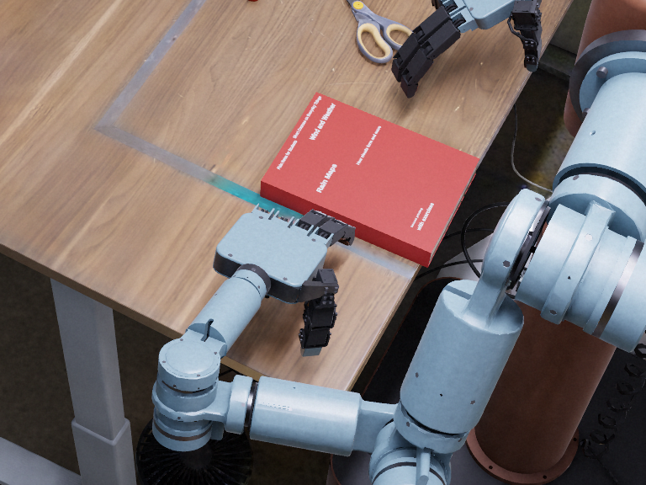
The scissors at (x=357, y=7) sits 1.98 metres from the camera.
Measured point to point, the spot at (x=32, y=374) and the scissors at (x=357, y=7) are 1.04 metres apart.
From where the picture was taken, the red book at (x=386, y=163) is about 1.80 metres away.
The red book at (x=386, y=163) and the spot at (x=521, y=73) sit about 0.28 metres from each other.
Of the spot at (x=9, y=60) and the spot at (x=32, y=374), the one farther from the camera is the spot at (x=32, y=374).
